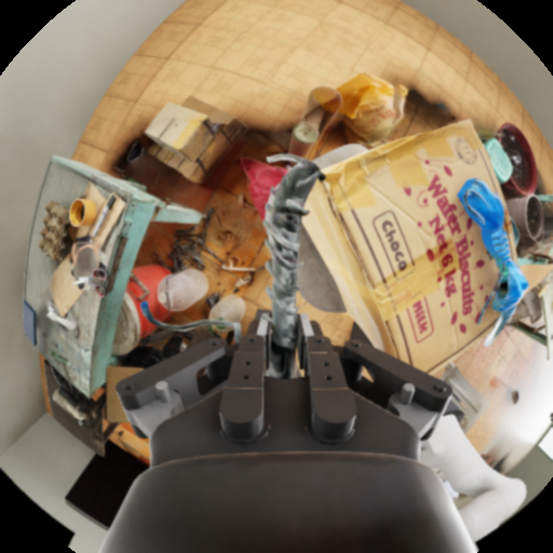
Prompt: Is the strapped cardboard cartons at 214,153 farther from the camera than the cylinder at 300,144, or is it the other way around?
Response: strapped cardboard cartons

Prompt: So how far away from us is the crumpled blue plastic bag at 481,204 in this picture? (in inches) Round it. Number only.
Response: 8

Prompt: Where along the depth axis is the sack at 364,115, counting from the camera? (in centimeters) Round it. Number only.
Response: 81

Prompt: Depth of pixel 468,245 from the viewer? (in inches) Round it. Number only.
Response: 9

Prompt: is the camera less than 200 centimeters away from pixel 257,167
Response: Yes

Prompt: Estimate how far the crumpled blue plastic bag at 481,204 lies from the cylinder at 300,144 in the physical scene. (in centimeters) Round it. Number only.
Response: 76

